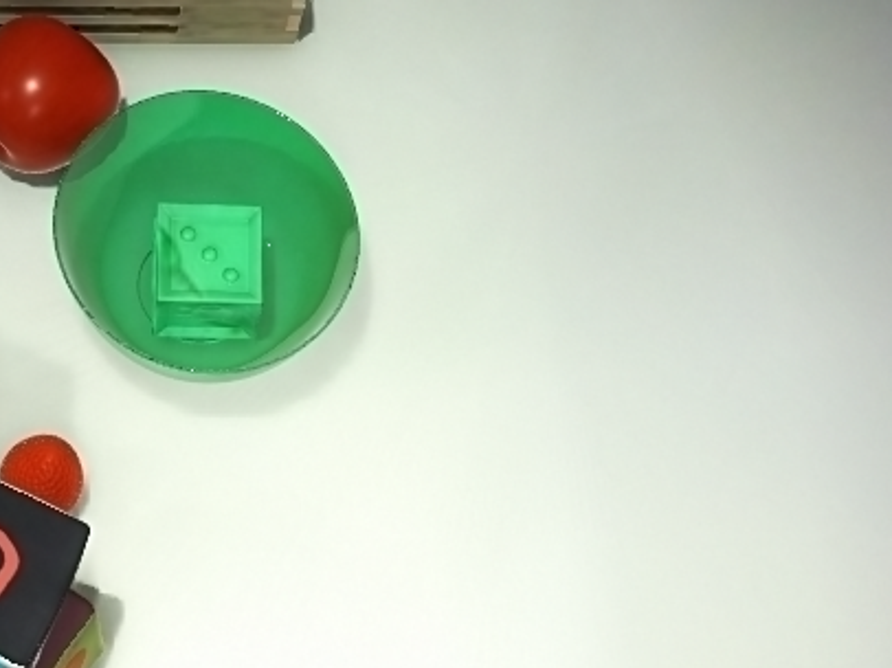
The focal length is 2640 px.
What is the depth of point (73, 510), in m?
1.350
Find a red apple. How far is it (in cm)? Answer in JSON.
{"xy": [56, 71], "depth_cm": 133.4}
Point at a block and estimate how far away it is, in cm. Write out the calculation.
Location: (227, 258)
Edge pixels: (152, 270), (263, 270)
Apparent size = 263 − 152 = 111 px
Real size ≈ 5.6 cm
Depth = focal length × real size ÷ apparent size = 2640 × 5.6 ÷ 111 = 133.2 cm
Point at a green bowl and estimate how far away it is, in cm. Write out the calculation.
Location: (113, 297)
Edge pixels: (98, 127), (311, 340)
Apparent size = √((311 − 98)² + (340 − 127)²) = 301 px
Real size ≈ 15.2 cm
Depth = focal length × real size ÷ apparent size = 2640 × 15.2 ÷ 301 = 133.3 cm
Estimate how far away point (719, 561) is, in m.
1.405
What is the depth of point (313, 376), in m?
1.393
